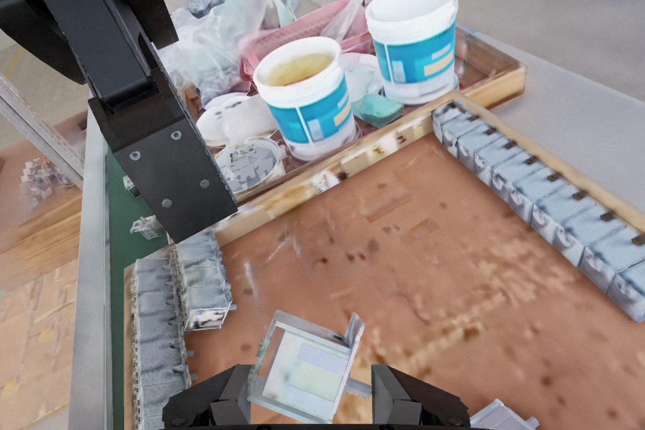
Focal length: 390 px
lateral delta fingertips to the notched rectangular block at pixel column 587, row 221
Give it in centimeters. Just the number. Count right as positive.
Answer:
+19.6
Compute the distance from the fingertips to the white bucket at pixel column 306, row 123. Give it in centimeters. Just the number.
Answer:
39.6
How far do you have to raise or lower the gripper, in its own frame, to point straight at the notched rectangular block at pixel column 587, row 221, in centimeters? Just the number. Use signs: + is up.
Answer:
+7.8
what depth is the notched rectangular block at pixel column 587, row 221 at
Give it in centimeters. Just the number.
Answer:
26.8
